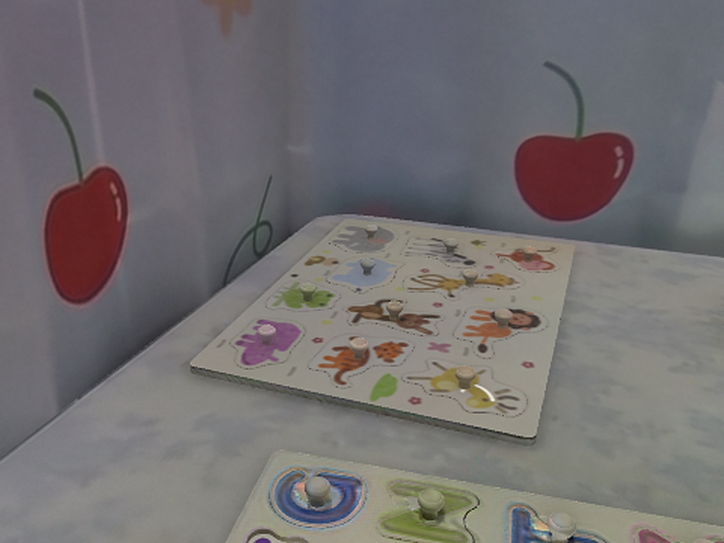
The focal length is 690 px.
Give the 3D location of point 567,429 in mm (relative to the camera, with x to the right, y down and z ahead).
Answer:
(118, 90, 404)

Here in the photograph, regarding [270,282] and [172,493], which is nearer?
[172,493]

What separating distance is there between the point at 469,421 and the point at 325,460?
8.9 centimetres

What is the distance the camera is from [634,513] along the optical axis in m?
0.335

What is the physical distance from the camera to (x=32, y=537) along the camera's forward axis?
31.6cm

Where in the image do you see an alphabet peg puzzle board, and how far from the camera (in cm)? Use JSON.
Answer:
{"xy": [490, 512], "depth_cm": 33.3}

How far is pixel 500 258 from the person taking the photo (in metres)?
0.617

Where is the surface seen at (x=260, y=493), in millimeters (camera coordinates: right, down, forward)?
(-50, 110, 339)

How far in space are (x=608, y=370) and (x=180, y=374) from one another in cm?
28.1

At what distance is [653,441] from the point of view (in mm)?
396

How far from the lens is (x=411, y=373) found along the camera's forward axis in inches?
17.42

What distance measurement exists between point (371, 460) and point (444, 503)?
0.197 feet

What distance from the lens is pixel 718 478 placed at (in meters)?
0.369

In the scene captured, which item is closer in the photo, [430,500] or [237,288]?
[430,500]

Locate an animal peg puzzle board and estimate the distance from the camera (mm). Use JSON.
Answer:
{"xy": [522, 362], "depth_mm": 457}

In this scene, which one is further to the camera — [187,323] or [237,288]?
[237,288]

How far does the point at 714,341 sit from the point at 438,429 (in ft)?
0.755

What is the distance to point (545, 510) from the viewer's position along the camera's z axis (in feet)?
1.098

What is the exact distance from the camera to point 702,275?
23.87 inches
